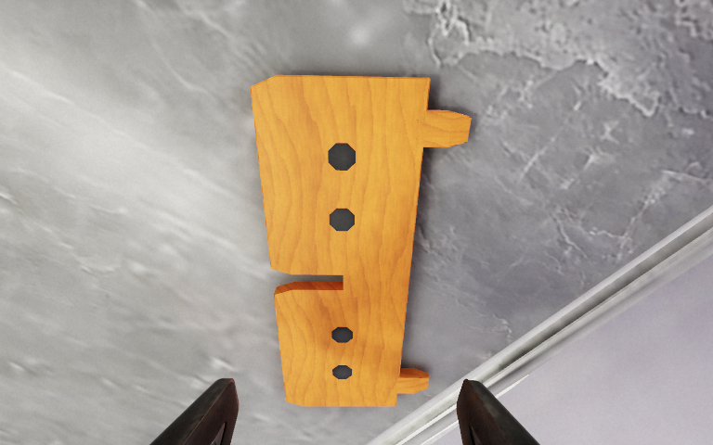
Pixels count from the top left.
- What distance is the orange divider at 329,146 from the camera at in centimeters? A rough figure will do. Spell it out.
- Nine centimetres.
- Distance, the spot at 503,376 to the orange divider at 329,146 in centimeters? A rough figure will do. Spell it out.
- Fifteen centimetres.
- In terms of depth, which comes first from the camera: the spot at 503,376 or the spot at 291,300?
- The spot at 291,300.
- What's the distance to the spot at 321,409 from the camera position in centimeters? A rough figure will do. Spell it out.
- Fifteen centimetres.
